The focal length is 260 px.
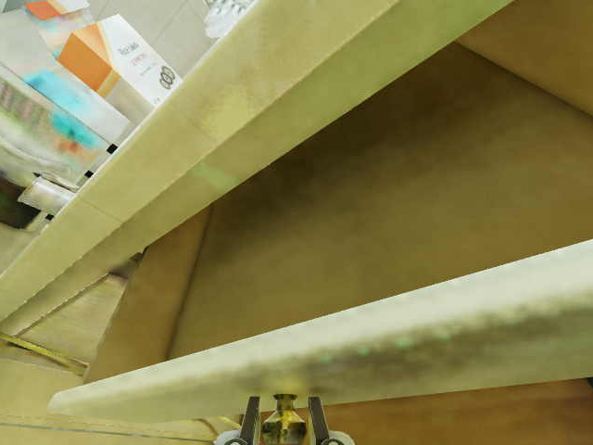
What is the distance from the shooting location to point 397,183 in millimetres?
262

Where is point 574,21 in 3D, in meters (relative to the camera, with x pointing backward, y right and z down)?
(-0.168, 0.170, -0.123)

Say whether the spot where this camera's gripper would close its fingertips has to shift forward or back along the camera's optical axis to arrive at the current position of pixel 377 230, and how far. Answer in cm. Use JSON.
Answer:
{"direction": "forward", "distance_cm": 8.6}

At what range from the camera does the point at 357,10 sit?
15.4 cm

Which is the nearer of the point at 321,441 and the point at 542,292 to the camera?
the point at 542,292

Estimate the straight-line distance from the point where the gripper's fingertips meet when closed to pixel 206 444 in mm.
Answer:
1068

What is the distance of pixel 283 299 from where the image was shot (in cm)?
26.2

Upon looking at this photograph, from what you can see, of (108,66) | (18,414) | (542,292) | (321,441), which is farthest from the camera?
(18,414)

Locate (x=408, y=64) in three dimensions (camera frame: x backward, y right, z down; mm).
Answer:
(-187, 78, -112)

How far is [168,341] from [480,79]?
18.78 inches

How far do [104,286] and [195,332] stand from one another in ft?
0.563

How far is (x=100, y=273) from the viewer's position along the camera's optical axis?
0.373 meters

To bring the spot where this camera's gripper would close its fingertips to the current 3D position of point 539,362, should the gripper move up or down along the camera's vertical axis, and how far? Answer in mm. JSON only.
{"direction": "up", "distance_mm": 56}

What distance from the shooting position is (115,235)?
311 millimetres

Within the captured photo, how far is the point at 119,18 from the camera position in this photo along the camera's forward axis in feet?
1.301

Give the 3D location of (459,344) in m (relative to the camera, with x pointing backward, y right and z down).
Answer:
(-0.099, 0.060, 0.045)

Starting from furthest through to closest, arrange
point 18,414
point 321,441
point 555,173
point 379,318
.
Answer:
point 18,414 → point 555,173 → point 321,441 → point 379,318

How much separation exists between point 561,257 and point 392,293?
12.9 cm

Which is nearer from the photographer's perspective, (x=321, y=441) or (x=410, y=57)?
(x=321, y=441)

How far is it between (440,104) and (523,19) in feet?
0.290

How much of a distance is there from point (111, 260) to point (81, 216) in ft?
0.343

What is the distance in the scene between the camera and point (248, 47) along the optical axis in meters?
0.164

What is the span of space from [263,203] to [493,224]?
11.24 inches

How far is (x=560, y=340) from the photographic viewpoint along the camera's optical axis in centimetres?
9.7

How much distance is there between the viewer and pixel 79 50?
0.332 m

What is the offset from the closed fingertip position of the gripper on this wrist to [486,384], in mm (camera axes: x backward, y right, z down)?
(11, 111, -28)

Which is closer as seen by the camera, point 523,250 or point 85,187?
point 523,250
